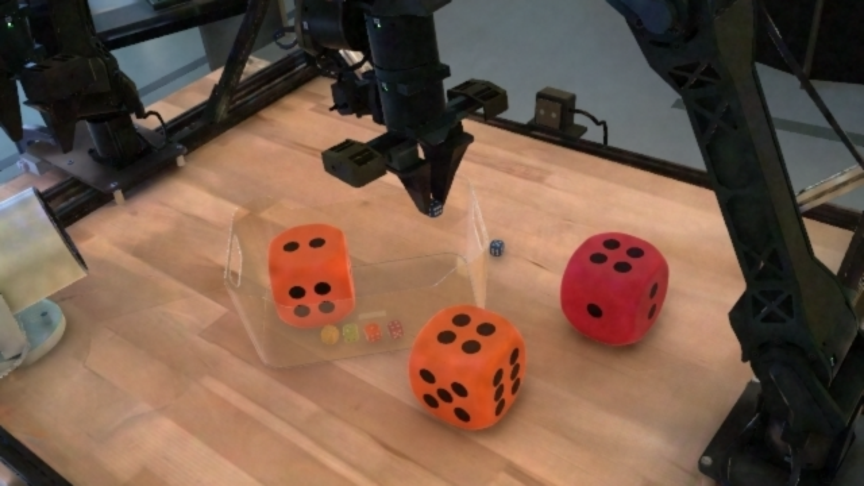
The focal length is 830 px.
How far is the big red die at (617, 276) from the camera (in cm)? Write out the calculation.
Physical span ≈ 10.8 cm
Edges: (594, 340), (633, 236)
Apparent span = √((633 − 594)² + (340 − 236)²) = 111 px
Depth = focal length × physical span / apparent span = 830 × 10.8 / 111 = 80.8 cm
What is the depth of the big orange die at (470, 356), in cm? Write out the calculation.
Physical span ≈ 10.7 cm
Edges: (440, 418), (493, 312)
Apparent span = √((493 − 440)² + (418 − 312)²) = 119 px
Depth = focal length × physical span / apparent span = 830 × 10.7 / 119 = 74.6 cm
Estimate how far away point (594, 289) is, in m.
0.780
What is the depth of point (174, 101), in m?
1.335
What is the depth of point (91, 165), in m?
1.144
